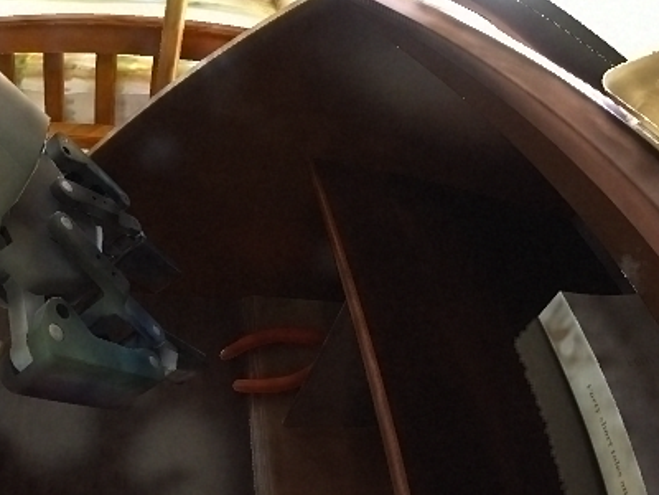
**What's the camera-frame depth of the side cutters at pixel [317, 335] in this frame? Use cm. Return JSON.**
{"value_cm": 32.0}

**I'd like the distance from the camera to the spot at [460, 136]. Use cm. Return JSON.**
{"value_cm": 28.0}

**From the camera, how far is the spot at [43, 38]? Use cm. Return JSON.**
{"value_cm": 54.3}

